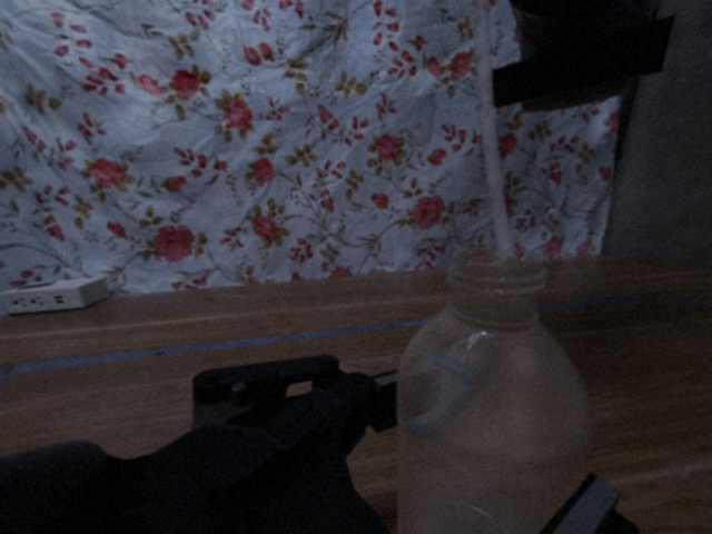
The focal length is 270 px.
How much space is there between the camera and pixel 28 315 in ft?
1.736

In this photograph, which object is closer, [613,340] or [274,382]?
[274,382]

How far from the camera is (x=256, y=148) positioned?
1.952 ft

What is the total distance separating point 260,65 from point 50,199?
1.749ft

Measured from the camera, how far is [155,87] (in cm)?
54.5

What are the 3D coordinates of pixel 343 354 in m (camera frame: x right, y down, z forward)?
(-0.017, 0.116, 0.357)

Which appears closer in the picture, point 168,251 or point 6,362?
point 6,362

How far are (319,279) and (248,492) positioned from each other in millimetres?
596

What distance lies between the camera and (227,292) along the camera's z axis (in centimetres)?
60.3

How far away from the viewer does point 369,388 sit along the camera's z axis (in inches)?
4.37

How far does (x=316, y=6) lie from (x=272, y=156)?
306 mm

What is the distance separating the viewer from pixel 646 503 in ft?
0.591

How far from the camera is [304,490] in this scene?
6.8 cm

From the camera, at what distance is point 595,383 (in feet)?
0.940

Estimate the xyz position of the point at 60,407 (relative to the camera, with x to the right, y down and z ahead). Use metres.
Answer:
(-0.315, 0.150, 0.288)

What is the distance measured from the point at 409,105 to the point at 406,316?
480 mm

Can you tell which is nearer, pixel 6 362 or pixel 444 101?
pixel 6 362
